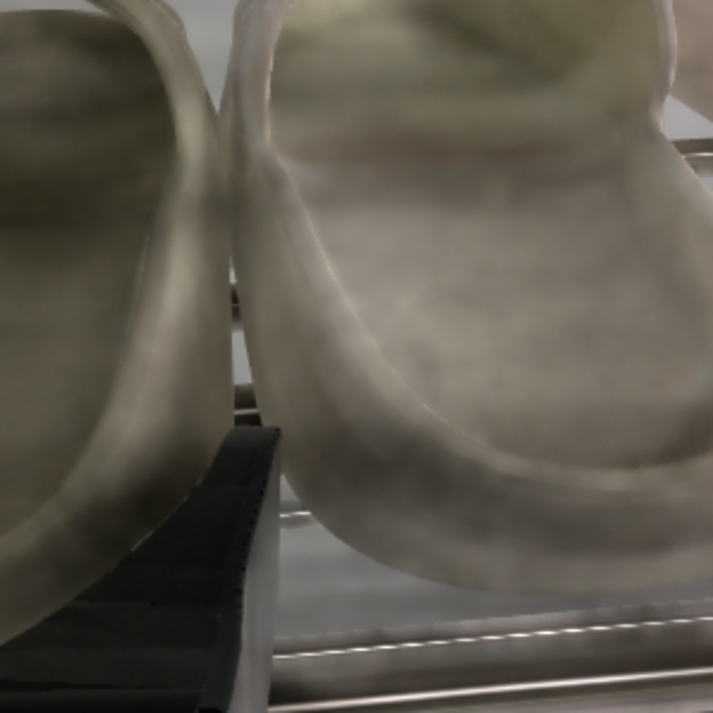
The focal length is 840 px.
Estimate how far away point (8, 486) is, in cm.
12.2
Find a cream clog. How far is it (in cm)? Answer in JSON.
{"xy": [539, 431], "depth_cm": 12.8}
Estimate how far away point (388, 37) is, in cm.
29.3
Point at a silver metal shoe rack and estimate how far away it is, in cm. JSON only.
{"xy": [422, 704], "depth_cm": 11.4}
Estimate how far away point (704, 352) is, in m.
0.14
